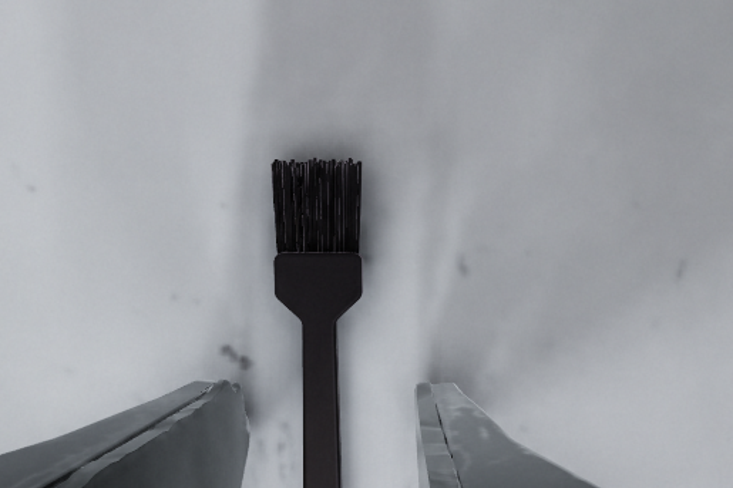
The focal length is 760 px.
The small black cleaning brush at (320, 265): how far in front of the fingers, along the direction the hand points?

1.1 cm from the fingertips.

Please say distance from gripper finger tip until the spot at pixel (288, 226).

Estimated at 2.0 cm.

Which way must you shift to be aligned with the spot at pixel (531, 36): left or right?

Going by the photo, right.

